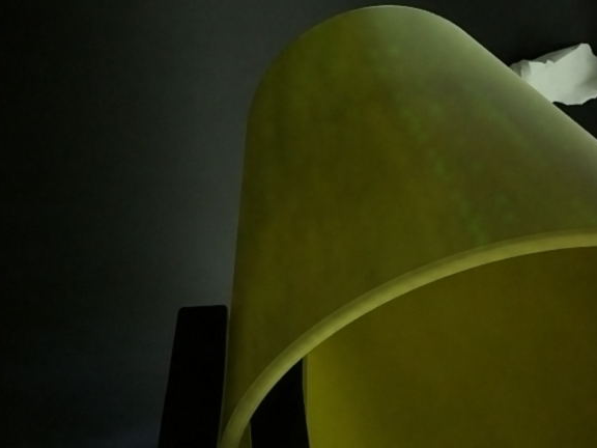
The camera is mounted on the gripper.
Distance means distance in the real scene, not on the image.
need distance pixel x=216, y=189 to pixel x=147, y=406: 15.5 cm
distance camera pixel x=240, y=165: 30.7 cm
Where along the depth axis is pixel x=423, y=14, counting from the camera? 14.3 cm
